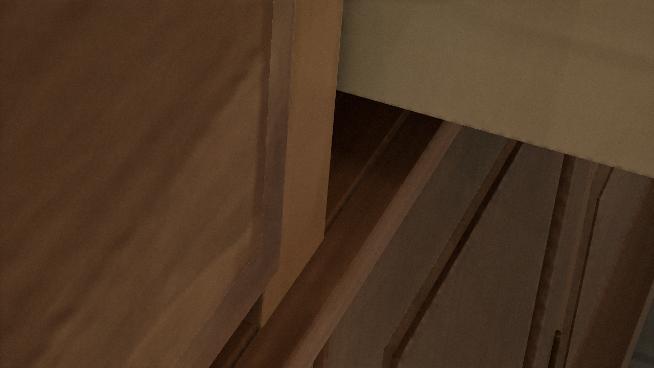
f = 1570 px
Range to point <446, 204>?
Looking through the camera, point <446, 204> is about 47.5cm away.
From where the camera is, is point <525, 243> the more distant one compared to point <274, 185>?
Yes.
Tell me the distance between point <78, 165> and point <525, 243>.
In the real scene, point <78, 165> and point <525, 243> are separated by 46.7cm, point to point.
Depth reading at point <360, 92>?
Point <360, 92> is at a depth of 36.7cm.
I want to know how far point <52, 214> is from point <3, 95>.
The distance from point <52, 214> to point <3, 95> is 2.6cm.
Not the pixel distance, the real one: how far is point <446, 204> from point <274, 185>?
In the real scene, point <446, 204> and point <274, 185> are separated by 17.4cm, point to point.
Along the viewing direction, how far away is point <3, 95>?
The camera depth at point <3, 95> is 18.7cm.
